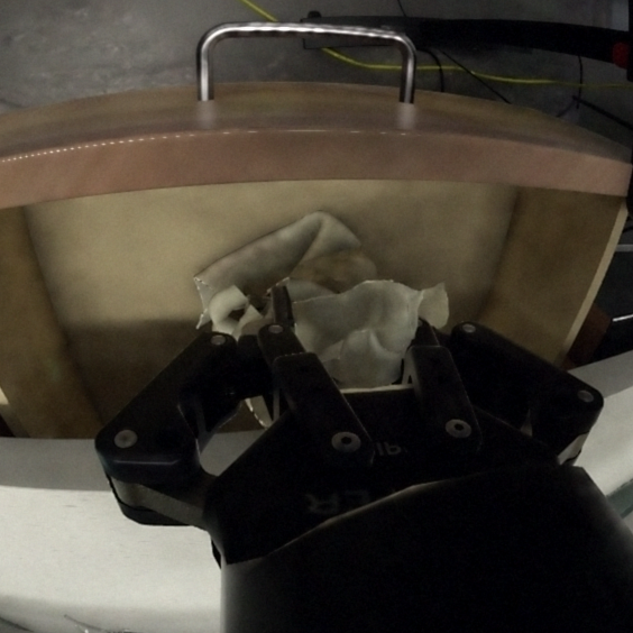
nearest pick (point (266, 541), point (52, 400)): point (266, 541)
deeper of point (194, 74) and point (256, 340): point (194, 74)
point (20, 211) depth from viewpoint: 0.205 m
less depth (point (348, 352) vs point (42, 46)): point (348, 352)
